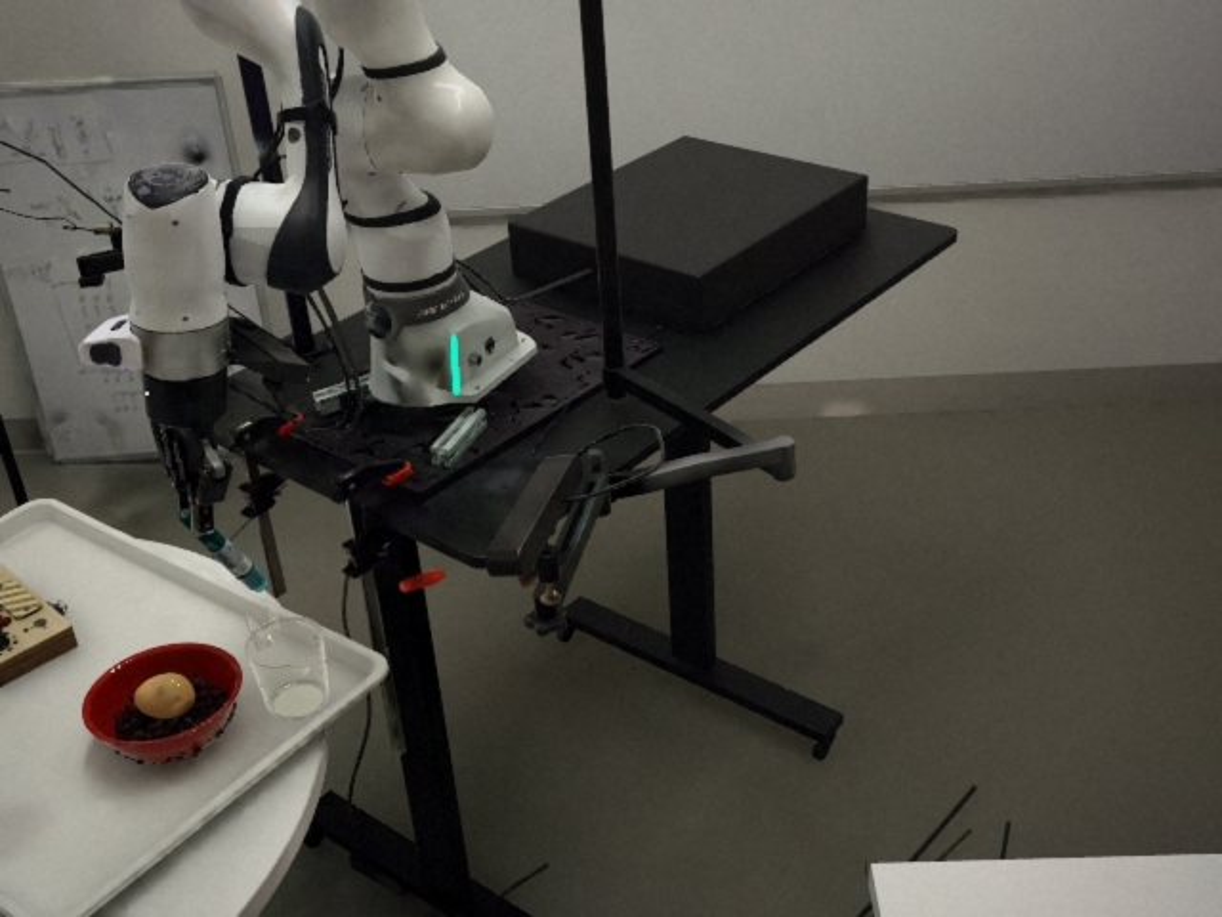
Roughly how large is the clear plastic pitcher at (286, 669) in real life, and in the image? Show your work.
True span: about 11.0 cm
Endpoints: (282, 617), (291, 719)
Span in pixels = sqrt((291 - 282)^2 + (719 - 617)^2) = 102 px
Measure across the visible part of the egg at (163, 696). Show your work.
True span: about 5.7 cm
Endpoints: (139, 709), (190, 684)
Span in pixels = sqrt((190 - 139)^2 + (709 - 684)^2) = 57 px
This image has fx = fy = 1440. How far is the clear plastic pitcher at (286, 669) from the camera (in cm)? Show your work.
Depth = focal length * true span / span in pixels = 1440 * 11.0 / 102 = 155.3 cm
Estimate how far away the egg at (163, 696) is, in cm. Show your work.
Depth = focal length * true span / span in pixels = 1440 * 5.7 / 57 = 144.0 cm
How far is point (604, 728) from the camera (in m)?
2.564
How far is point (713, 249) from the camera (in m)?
2.021
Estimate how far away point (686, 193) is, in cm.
220.2
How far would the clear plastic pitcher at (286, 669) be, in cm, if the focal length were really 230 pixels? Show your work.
Depth = focal length * true span / span in pixels = 230 * 11.0 / 102 = 24.8 cm
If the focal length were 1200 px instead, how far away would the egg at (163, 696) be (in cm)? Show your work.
Depth = focal length * true span / span in pixels = 1200 * 5.7 / 57 = 120.0 cm
